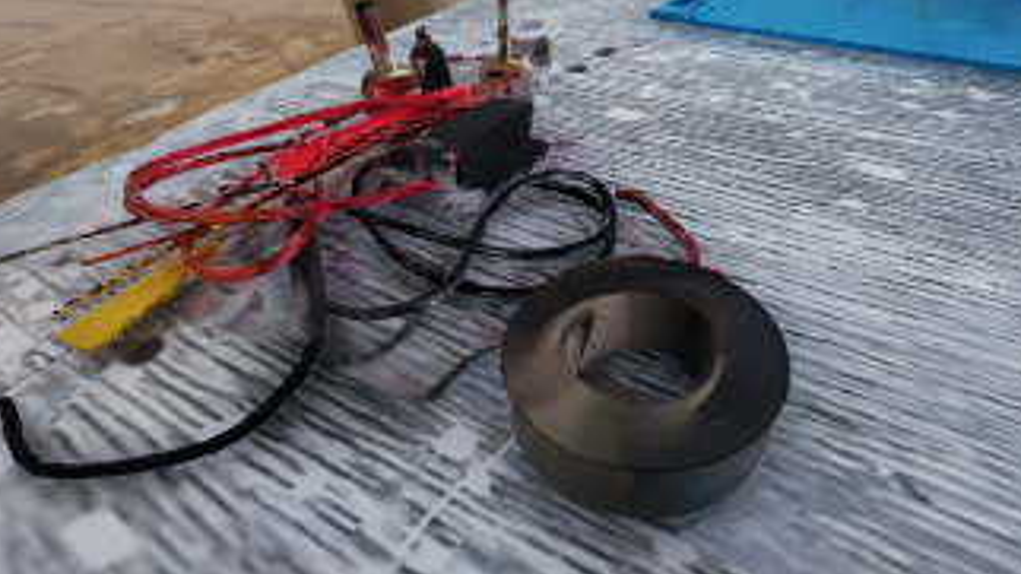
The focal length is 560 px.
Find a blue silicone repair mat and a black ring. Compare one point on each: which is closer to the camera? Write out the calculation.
Blue silicone repair mat: pixel (940, 4), depth ≈ 30.3 cm
Black ring: pixel (543, 401), depth ≈ 11.1 cm
Comparison: 11.1 < 30.3
Closer: black ring
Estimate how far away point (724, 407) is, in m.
0.107
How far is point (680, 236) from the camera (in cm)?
16.7
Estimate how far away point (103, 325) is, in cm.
15.1
